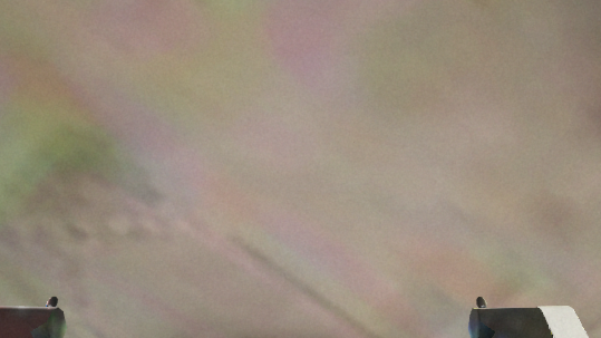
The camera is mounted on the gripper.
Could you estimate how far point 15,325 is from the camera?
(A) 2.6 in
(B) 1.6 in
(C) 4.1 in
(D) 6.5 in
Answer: (C) 4.1 in
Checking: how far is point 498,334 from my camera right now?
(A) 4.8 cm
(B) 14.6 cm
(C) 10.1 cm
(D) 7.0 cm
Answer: (C) 10.1 cm
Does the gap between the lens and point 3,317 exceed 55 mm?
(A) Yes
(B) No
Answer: (A) Yes
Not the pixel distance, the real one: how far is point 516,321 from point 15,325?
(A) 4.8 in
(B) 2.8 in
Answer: (B) 2.8 in
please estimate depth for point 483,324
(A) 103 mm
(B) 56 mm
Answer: (A) 103 mm
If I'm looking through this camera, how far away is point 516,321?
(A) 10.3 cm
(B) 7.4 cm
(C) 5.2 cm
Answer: (A) 10.3 cm
